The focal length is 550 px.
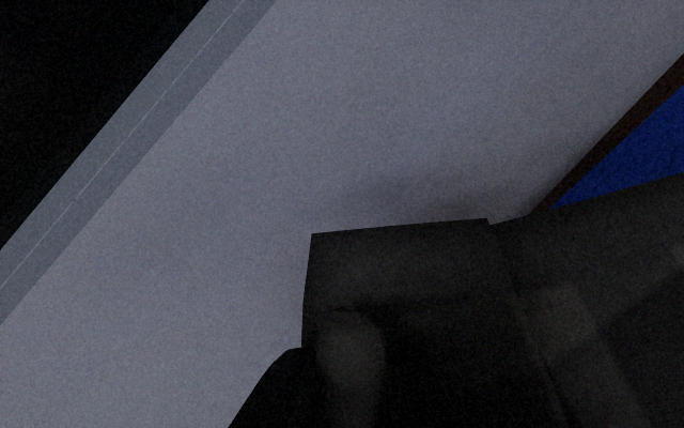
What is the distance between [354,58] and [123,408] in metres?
0.364

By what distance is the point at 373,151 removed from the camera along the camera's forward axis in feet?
1.536

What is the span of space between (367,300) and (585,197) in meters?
0.389

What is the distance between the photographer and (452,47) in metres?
0.450

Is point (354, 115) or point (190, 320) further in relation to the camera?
point (190, 320)

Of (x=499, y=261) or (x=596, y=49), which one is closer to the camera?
(x=499, y=261)

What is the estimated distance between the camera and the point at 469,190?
1.767ft

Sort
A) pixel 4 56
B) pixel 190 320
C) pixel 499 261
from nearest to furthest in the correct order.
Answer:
1. pixel 499 261
2. pixel 4 56
3. pixel 190 320

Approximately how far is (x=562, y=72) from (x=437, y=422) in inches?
20.19

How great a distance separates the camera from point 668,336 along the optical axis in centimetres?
10.9

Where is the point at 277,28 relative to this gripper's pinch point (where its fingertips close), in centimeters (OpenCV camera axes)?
(-4.7, -15.6, 29.3)

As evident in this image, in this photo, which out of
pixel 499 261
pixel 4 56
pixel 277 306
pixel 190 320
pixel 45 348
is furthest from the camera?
pixel 277 306

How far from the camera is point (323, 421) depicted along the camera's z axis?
2.98 inches

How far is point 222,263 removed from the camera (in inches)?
18.15

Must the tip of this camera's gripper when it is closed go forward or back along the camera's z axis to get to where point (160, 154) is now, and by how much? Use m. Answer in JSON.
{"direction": "forward", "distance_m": 0.303}

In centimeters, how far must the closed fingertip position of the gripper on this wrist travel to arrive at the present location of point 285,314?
43.6

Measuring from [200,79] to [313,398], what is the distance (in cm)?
33.5

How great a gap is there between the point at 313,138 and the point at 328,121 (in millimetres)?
18

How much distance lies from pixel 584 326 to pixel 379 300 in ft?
0.132

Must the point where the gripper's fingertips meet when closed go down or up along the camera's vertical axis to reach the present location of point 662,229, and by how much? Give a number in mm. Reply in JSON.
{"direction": "up", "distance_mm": 24}

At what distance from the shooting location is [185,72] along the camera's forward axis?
372 mm

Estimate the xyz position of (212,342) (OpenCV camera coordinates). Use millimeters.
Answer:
(-118, 117, 498)

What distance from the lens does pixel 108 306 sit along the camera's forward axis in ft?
1.431

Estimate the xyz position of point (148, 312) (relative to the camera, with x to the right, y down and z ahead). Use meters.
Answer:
(-0.160, 0.082, 0.454)

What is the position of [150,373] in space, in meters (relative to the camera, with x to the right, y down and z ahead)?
(-0.170, 0.141, 0.486)

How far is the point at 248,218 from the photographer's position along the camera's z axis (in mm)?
450
